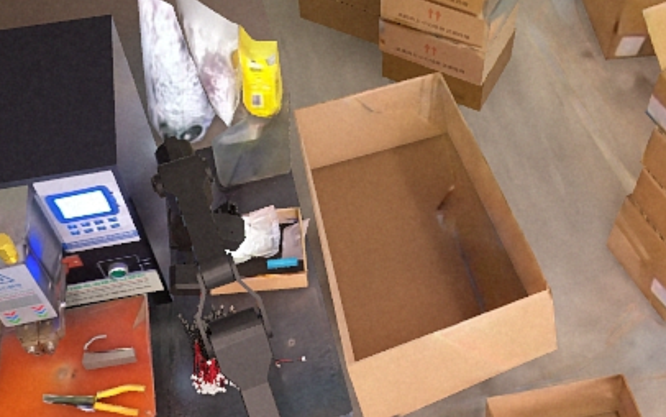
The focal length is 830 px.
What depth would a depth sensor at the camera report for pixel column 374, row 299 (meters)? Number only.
1.95
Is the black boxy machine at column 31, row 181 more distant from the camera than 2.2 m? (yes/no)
no
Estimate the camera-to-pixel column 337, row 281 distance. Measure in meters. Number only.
1.98
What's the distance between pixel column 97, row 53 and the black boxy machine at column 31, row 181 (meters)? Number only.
0.23
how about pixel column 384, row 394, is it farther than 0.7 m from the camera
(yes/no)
yes
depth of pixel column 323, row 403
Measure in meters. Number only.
1.27
